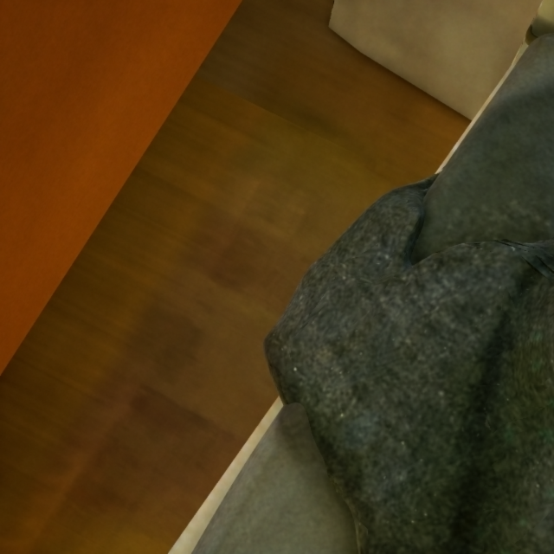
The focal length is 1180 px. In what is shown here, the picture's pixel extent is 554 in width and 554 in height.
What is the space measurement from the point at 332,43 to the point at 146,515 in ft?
1.555

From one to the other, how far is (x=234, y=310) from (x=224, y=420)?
101 mm

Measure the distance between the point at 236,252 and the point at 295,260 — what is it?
55 mm

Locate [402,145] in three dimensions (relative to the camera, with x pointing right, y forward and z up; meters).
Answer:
(0.118, 1.111, 0.123)

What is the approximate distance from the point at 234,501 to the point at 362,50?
64.9 cm

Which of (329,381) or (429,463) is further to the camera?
(329,381)

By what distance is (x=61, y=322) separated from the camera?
1.100m

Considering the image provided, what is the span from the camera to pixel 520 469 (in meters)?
0.496

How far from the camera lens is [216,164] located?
1116 mm

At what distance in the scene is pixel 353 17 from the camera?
3.543ft

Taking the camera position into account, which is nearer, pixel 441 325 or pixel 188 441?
pixel 441 325

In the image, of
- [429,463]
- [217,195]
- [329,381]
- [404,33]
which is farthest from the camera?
[217,195]

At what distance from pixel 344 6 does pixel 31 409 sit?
1.529ft

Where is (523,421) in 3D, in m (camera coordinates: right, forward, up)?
(0.104, 0.502, -0.061)

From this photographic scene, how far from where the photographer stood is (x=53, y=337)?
1.098 m

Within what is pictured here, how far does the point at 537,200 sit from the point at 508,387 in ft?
0.381

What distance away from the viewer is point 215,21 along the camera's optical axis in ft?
2.696

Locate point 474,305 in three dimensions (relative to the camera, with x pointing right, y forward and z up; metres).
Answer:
(0.090, 0.536, -0.013)

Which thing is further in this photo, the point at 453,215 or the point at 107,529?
the point at 107,529

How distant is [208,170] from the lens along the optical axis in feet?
3.661

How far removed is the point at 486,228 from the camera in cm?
58.3

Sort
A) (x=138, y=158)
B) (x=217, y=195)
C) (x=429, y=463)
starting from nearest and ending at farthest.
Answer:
(x=429, y=463)
(x=138, y=158)
(x=217, y=195)

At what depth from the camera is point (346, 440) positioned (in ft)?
1.833
